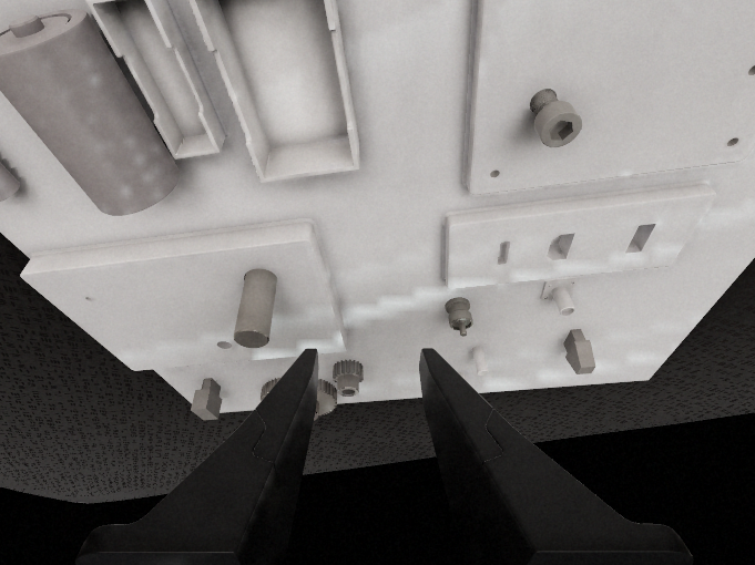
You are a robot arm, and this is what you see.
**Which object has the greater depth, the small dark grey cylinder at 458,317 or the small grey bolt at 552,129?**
the small dark grey cylinder

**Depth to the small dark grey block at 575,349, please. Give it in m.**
roughly 0.269 meters

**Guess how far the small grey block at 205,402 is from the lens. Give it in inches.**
roughly 12.1 inches

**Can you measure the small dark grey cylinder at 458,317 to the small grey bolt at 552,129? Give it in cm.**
roughly 12.5 centimeters

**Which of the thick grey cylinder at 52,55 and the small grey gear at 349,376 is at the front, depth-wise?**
the thick grey cylinder

